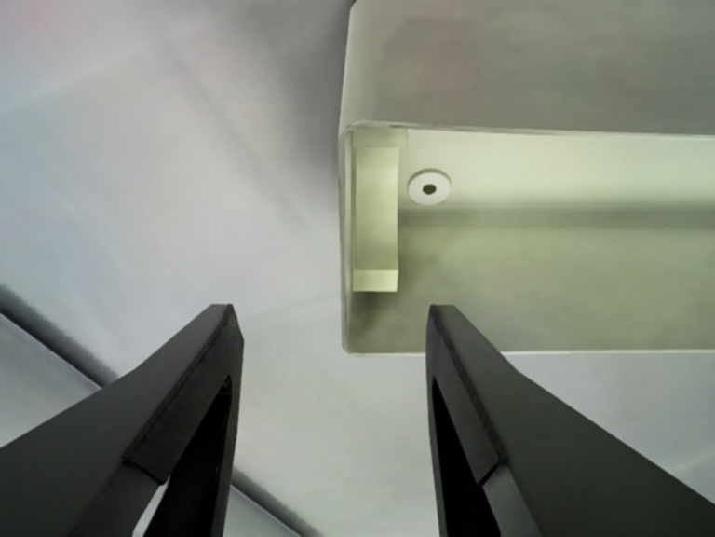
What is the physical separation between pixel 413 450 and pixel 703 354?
0.520ft

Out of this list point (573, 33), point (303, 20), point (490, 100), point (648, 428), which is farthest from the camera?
point (648, 428)

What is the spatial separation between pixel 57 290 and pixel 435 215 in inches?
6.31

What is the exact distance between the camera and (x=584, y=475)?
7.3 centimetres

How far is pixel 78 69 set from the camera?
21.4 cm

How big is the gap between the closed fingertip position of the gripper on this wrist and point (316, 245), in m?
0.135

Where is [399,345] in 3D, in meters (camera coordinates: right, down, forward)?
(0.013, 0.024, 0.214)

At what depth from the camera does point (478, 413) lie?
0.288 ft

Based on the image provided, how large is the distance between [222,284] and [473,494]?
189 mm

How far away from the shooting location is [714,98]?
0.528ft

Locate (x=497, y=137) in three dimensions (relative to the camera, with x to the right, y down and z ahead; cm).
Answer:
(4.5, -4.2, 22.6)

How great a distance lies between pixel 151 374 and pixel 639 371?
0.291 meters

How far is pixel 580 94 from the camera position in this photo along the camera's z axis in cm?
16.0

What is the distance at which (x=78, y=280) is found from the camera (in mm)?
285

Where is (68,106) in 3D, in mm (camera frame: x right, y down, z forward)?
(-93, -52, 224)

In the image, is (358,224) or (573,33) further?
(358,224)

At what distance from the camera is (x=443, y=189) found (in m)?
0.240

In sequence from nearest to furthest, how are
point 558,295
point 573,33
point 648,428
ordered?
point 573,33 → point 558,295 → point 648,428

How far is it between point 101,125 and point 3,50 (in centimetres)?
3.5

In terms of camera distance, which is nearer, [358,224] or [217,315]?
[217,315]

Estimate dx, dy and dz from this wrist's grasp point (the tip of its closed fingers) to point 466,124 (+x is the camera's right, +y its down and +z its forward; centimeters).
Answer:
(2.8, -4.3, 1.3)

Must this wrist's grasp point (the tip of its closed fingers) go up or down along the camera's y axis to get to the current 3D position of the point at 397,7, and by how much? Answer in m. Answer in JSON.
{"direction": "up", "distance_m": 0.081}

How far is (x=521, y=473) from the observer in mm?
74

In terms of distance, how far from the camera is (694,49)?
0.174 m

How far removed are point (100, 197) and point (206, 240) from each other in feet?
0.136

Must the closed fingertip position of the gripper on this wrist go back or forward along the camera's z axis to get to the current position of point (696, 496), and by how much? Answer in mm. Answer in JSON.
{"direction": "back", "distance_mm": 69}

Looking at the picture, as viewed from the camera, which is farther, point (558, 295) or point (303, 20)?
point (558, 295)
